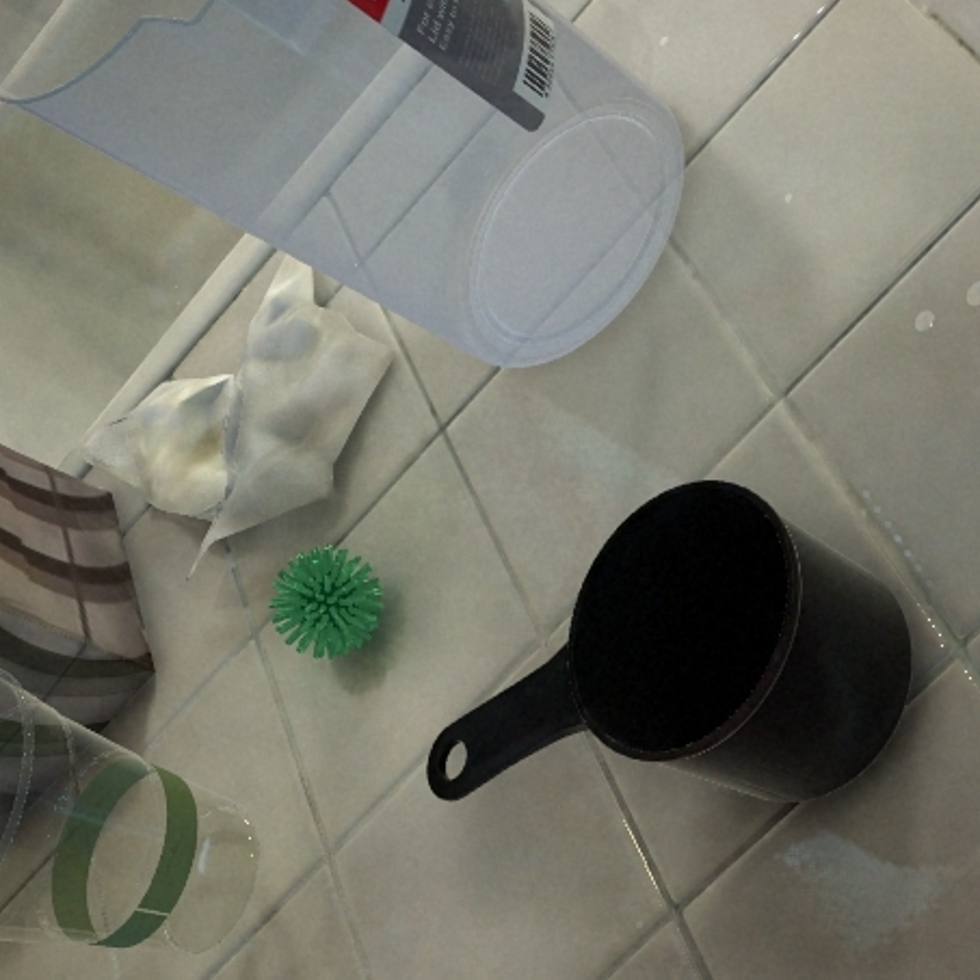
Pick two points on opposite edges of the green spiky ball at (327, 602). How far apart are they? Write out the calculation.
Physical size ≈ 4.0 cm
Edges: (272, 616), (382, 589)
Size in the image = √((382 − 272)² + (616 − 589)²) = 113 px
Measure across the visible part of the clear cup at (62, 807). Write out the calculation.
Physical size ≈ 7.6 cm
Edges: (59, 945), (64, 716)
Size in the image = √((64 − 59)² + (945 − 716)²) = 229 px
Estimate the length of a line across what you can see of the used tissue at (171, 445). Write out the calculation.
Physical size ≈ 5.7 cm
Edges: (140, 494), (217, 376)
Size in the image = √((217 − 140)² + (494 − 376)²) = 141 px
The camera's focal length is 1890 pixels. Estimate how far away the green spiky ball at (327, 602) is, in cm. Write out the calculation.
Distance = focal length × physical size / size in the image = 1890 × 4.0 / 113 = 66.9 cm
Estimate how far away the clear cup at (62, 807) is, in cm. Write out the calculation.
Distance = focal length × physical size / size in the image = 1890 × 7.6 / 229 = 62.7 cm
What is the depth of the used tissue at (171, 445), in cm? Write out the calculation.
Distance = focal length × physical size / size in the image = 1890 × 5.7 / 141 = 76.4 cm
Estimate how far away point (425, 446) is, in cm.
69.5
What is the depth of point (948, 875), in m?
0.480
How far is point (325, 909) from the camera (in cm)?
63.4
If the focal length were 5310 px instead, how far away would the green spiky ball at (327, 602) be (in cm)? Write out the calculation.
Distance = focal length × physical size / size in the image = 5310 × 4.0 / 113 = 188.0 cm
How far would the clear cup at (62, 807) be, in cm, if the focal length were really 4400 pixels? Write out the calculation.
Distance = focal length × physical size / size in the image = 4400 × 7.6 / 229 = 146.0 cm
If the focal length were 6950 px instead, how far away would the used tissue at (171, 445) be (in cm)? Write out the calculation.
Distance = focal length × physical size / size in the image = 6950 × 5.7 / 141 = 281.0 cm
